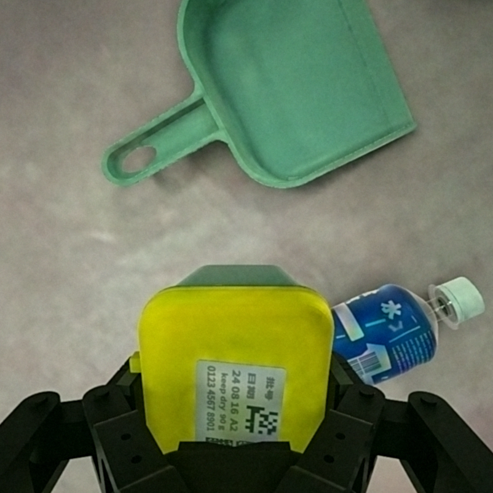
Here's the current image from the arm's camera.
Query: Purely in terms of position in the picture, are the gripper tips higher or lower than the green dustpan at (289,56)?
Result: lower
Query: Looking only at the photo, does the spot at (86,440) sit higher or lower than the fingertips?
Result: lower
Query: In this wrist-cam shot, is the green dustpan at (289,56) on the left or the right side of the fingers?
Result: right
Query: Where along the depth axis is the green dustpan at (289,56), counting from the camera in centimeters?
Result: 24.3
